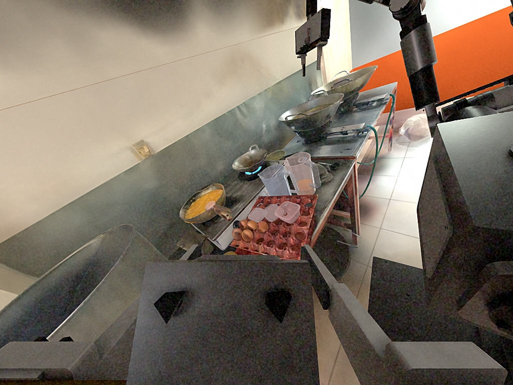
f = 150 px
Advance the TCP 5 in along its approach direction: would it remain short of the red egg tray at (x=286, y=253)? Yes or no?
yes
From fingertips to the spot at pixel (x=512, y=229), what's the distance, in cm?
about 28.2 cm
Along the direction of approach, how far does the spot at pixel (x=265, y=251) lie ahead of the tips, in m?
about 0.362 m
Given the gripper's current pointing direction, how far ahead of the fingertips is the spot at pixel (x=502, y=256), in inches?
about 2.0 in
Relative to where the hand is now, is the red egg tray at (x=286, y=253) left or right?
right
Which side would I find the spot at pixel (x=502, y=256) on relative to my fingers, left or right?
right
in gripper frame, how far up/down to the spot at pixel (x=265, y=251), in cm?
down by 22.5 cm
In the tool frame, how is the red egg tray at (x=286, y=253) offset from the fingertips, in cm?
right by 9.7 cm / down by 19.8 cm / forward by 30.7 cm
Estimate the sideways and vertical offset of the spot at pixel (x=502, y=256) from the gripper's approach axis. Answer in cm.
right by 30.3 cm / down by 3.7 cm
